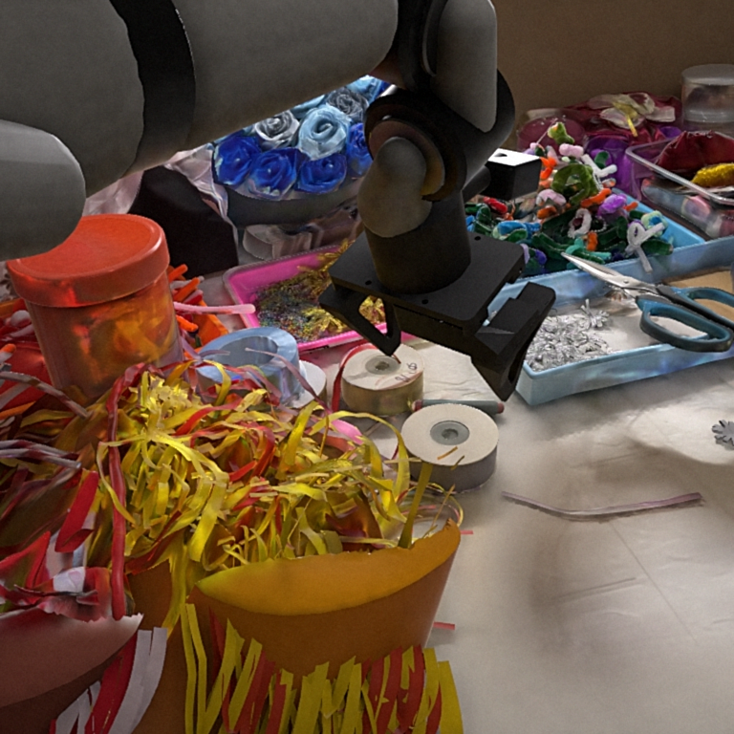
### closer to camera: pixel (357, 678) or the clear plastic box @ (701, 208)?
pixel (357, 678)

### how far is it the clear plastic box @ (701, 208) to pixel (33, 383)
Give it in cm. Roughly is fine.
64 cm

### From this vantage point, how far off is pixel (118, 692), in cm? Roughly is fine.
36 cm

